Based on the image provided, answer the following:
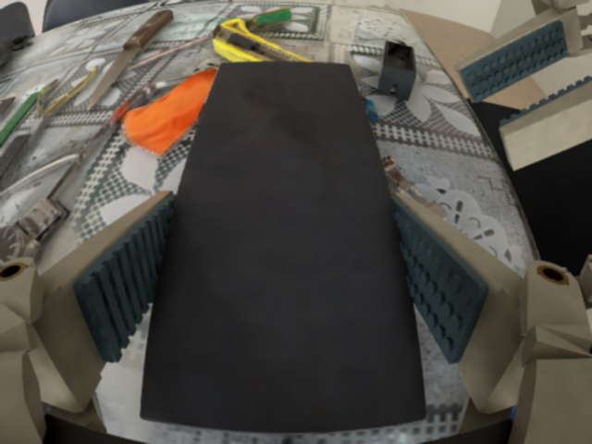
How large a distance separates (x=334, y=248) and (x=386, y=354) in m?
0.030

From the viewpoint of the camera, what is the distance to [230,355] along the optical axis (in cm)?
6.3

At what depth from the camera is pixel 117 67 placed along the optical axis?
218 mm

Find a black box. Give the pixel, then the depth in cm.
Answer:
[289,300], 7.1 cm

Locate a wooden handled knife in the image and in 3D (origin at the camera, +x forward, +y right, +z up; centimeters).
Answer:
(144, 33), at (24.1, -15.4, 19.2)

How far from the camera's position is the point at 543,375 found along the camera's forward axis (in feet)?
0.061

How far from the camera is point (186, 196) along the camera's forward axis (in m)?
0.087

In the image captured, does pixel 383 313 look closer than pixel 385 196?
Yes

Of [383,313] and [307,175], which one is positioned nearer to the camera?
[383,313]

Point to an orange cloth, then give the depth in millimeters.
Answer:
(145, 130), 168 millimeters

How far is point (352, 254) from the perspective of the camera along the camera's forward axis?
0.078m

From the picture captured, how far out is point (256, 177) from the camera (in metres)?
0.092

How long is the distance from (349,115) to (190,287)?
85 mm

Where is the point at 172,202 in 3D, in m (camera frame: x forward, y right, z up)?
(0.085, -0.036, 0.006)

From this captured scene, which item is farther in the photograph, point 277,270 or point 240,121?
point 240,121

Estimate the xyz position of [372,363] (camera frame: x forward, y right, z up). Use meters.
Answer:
(0.062, 0.017, -0.032)

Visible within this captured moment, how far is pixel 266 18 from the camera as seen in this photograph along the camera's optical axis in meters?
0.255

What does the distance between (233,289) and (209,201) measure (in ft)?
0.094

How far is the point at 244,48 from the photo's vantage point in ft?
0.674

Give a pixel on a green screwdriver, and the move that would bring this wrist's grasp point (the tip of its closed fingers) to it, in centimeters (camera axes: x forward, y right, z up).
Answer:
[267,18], offset (15.2, -2.3, 20.0)

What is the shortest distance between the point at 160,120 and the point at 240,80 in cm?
7.2
